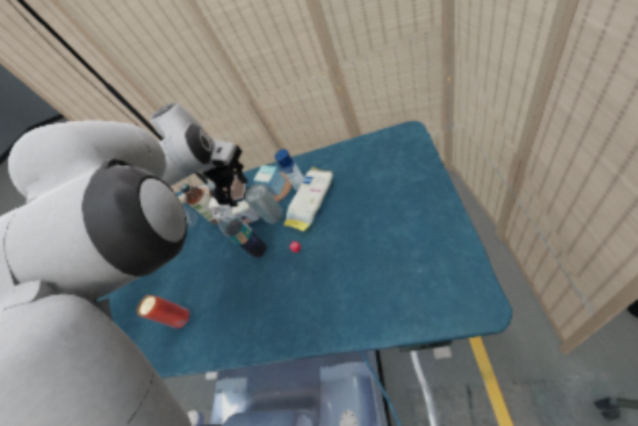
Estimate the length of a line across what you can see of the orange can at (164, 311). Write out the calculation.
True size ~ 14.3 cm
Edge pixels: (139, 303), (187, 319)
Size in the image = sqrt((187 - 139)**2 + (319 - 303)**2) = 51 px
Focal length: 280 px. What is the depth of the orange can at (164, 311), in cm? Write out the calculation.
Distance = focal length * true size / size in the image = 280 * 14.3 / 51 = 78.5 cm
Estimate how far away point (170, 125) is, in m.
0.614
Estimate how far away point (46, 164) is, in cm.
27.3
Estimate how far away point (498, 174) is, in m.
1.148
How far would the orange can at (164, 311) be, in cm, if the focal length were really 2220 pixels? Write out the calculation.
Distance = focal length * true size / size in the image = 2220 * 14.3 / 51 = 622.5 cm
